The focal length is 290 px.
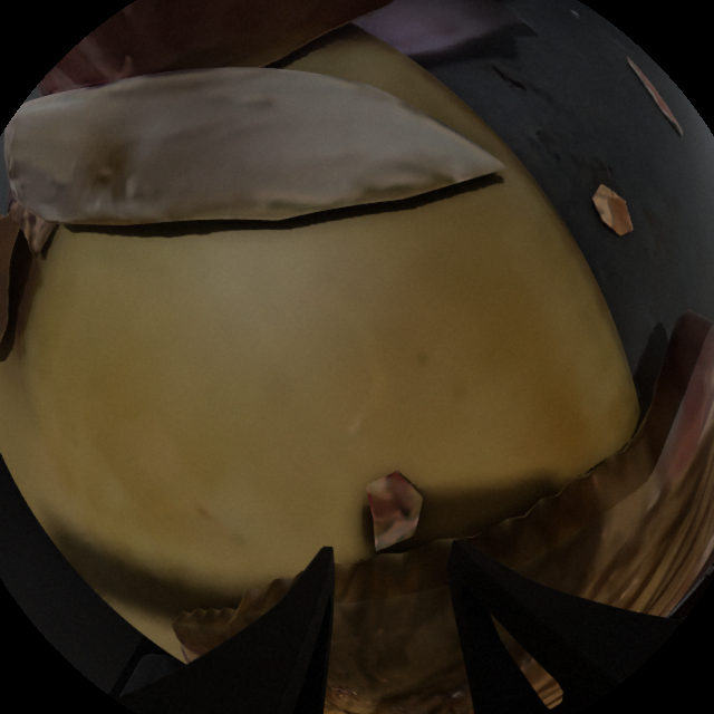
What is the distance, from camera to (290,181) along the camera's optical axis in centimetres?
7.8

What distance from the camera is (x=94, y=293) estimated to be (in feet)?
0.31

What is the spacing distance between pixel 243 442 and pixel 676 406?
0.628 ft

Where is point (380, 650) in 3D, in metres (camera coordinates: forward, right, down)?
(0.079, 0.010, 0.128)

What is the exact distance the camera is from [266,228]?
0.305ft

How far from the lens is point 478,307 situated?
0.10 meters

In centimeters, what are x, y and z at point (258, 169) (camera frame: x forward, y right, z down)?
(7.5, -3.1, -6.0)

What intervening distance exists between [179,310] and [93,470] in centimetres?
11.4

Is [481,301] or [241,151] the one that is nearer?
[241,151]

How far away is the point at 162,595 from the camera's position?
117 millimetres

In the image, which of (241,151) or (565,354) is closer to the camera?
(241,151)

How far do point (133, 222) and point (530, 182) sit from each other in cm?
15.8

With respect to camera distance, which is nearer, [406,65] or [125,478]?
[406,65]

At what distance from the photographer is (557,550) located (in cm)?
7.9

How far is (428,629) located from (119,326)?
183 millimetres

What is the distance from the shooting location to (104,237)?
91mm

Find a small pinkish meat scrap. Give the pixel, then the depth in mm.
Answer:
(604, 195), 106 mm

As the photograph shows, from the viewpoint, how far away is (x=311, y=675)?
0.04 metres
